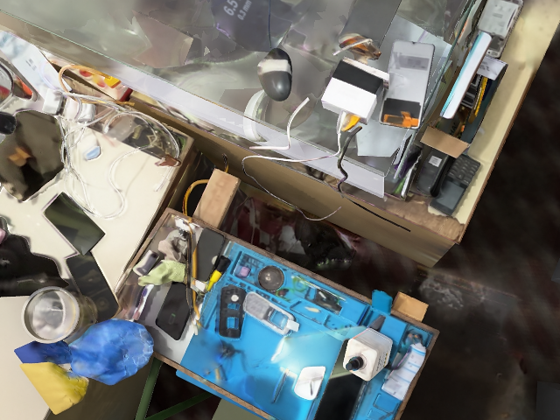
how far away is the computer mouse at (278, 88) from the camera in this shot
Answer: 1.17 m
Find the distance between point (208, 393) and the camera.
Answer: 2.05 m
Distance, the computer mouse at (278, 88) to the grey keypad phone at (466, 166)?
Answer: 0.46 m
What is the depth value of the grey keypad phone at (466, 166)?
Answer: 1.35 m
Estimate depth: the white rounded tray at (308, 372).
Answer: 1.38 m
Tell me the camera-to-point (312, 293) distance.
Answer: 1.40 m
